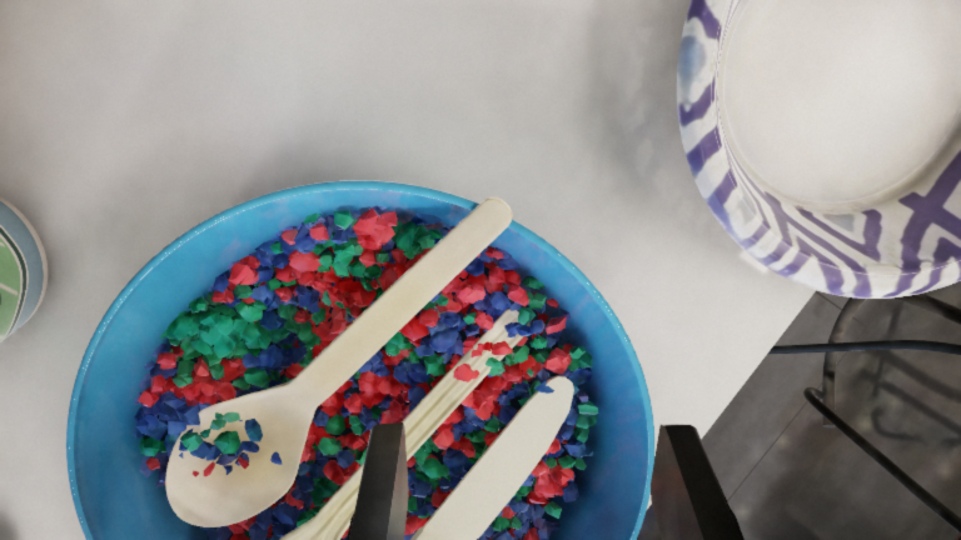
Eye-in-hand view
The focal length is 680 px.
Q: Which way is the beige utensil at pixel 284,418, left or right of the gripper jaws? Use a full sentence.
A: Relative to the end effector, the beige utensil at pixel 284,418 falls on the left.
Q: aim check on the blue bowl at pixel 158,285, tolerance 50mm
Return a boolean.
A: false
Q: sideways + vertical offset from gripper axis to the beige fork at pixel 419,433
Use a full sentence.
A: To line the gripper up with the beige fork at pixel 419,433 in its own frame, it should move 30mm to the left and 55mm down.
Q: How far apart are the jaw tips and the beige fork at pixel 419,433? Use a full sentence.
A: The distance separating the beige fork at pixel 419,433 from the fingertips is 89mm.
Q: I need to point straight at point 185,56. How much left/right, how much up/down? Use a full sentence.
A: The alignment correction needed for point 185,56 in the end effector's frame is 113mm to the left and 48mm up.
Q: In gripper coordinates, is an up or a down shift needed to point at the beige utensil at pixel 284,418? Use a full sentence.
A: In the gripper frame, the vertical direction toward the beige utensil at pixel 284,418 is down.
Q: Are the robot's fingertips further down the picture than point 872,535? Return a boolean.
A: False.
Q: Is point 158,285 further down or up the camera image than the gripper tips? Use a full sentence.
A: Point 158,285 is further up in the camera image.
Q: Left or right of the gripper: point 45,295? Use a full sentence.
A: To reach point 45,295, the hand has to go left.
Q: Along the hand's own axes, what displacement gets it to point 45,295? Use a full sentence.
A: In the end effector's own frame, reaching point 45,295 takes a move of 172mm to the left, 33mm down and 112mm forward.
